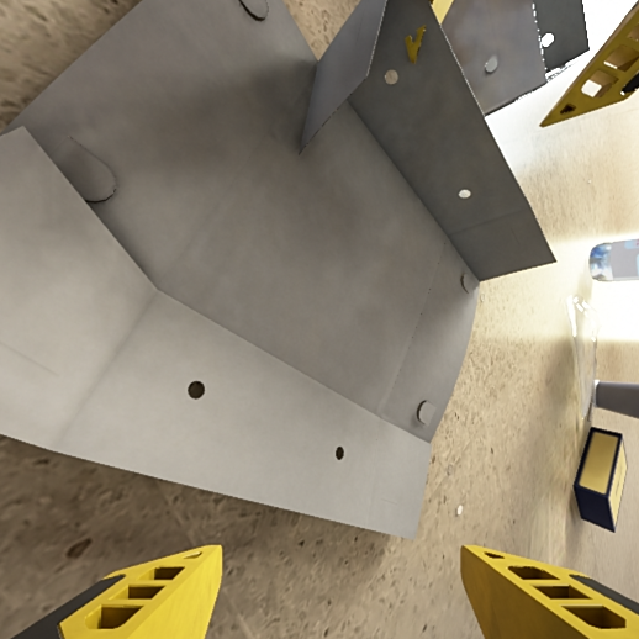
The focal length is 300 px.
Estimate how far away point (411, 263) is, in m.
0.28
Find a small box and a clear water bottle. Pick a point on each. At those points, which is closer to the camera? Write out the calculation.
Small box: at (598, 487), depth ~ 56.0 cm
Clear water bottle: at (612, 260), depth ~ 62.3 cm
Depths: 56.0 < 62.3
Answer: small box
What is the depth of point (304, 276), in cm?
20.8
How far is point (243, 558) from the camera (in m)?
0.18
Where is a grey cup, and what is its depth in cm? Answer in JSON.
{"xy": [610, 391], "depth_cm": 63.9}
